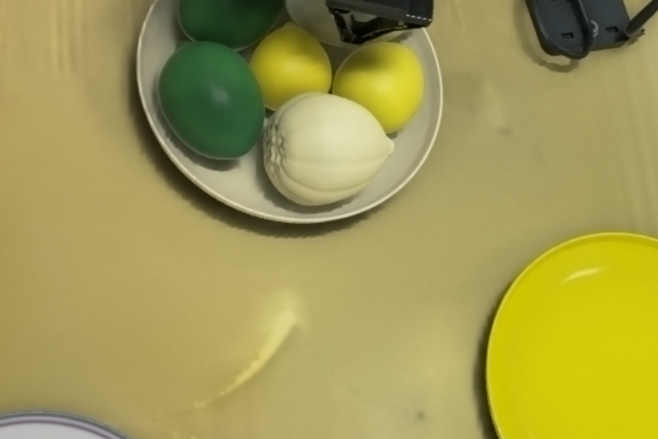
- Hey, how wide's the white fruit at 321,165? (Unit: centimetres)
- I'd put it at 7.0 centimeters.
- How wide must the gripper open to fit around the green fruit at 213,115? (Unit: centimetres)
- Just about 6.1 centimeters.
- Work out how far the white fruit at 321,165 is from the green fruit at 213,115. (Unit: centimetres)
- About 7.0 centimeters.
